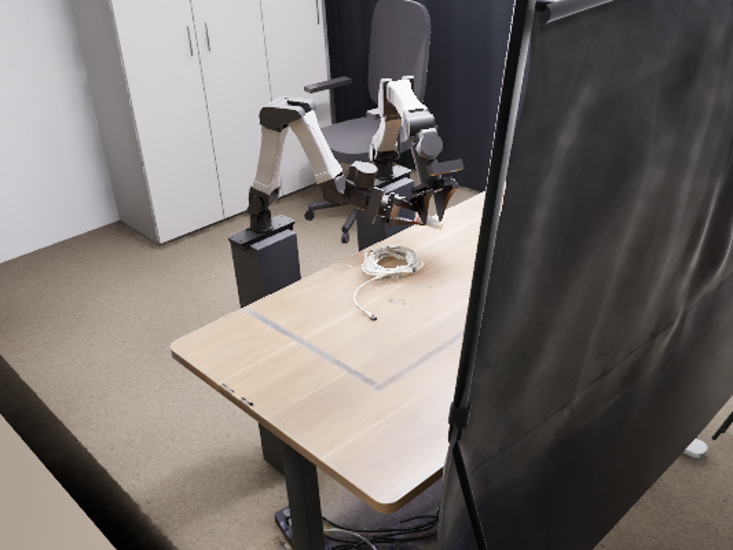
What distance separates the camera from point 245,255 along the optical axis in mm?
2341

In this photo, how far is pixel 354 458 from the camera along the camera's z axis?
1.511m

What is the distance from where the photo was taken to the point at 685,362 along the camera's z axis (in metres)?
1.923

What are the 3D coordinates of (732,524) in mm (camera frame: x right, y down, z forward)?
(1102, 752, 2437)

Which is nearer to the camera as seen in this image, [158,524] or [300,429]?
[300,429]

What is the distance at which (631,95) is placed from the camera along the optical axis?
3.656 ft

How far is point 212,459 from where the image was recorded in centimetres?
281.1

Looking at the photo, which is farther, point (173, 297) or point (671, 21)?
point (173, 297)

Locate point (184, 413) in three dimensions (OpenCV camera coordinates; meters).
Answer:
(-0.684, 0.521, 3.044)

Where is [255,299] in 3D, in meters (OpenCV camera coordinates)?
(-0.331, 0.071, 2.400)

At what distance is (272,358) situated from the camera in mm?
1809

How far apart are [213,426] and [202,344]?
117.6 cm

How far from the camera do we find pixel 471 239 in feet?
7.401

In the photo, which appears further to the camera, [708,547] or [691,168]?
[708,547]

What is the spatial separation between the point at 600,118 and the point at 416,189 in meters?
1.048

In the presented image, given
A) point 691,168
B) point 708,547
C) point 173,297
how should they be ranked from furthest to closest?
point 173,297 > point 708,547 > point 691,168

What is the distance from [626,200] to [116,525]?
79.32 inches

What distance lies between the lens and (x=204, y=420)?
3.003m

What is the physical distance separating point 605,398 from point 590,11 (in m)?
0.955

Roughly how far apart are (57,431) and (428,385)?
6.088 feet

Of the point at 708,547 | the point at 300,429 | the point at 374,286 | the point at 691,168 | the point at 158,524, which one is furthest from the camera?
the point at 158,524

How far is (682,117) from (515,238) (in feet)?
1.481

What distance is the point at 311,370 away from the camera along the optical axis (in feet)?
5.775
